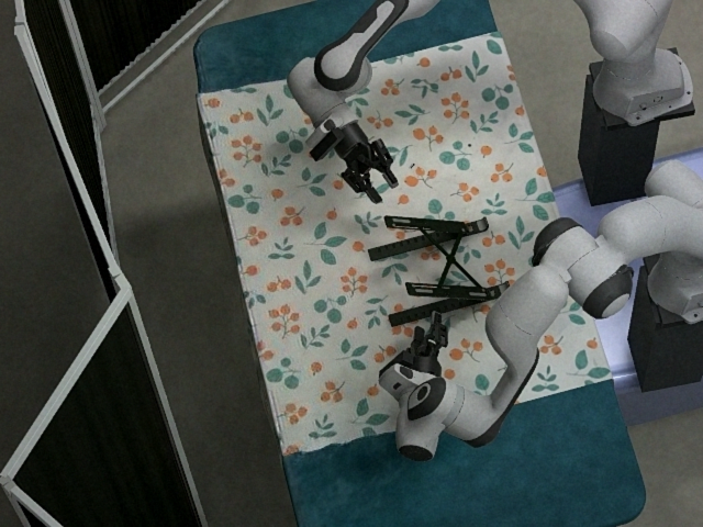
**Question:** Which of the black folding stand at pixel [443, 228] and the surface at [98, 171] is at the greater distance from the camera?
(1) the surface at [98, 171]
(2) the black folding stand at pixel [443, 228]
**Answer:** (1)

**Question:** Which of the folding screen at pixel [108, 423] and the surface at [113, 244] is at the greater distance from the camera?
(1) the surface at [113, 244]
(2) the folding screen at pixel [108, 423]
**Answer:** (1)

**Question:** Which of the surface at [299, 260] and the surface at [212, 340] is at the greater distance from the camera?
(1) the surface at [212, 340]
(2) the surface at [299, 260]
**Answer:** (1)

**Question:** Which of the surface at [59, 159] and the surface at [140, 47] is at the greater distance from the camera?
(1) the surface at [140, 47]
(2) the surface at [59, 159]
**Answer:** (1)

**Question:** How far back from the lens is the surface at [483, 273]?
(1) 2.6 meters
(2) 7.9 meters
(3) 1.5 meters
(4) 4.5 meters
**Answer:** (4)

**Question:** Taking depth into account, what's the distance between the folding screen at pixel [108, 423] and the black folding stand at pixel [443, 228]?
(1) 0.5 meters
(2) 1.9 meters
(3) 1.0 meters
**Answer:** (3)

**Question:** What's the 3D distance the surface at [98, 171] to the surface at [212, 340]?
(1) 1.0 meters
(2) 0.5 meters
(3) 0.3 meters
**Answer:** (2)

